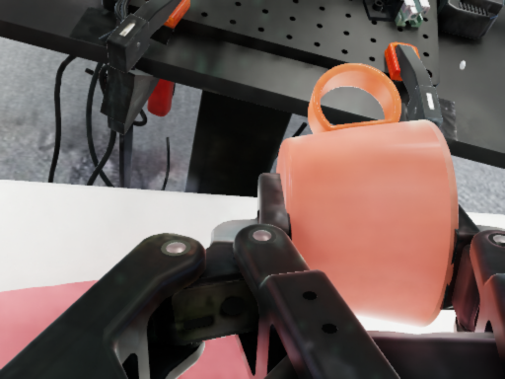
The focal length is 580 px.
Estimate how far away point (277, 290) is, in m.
0.10
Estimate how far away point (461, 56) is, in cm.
55.7
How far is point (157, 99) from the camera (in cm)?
57.8
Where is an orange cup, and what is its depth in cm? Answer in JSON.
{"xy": [384, 208], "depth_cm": 13.8}
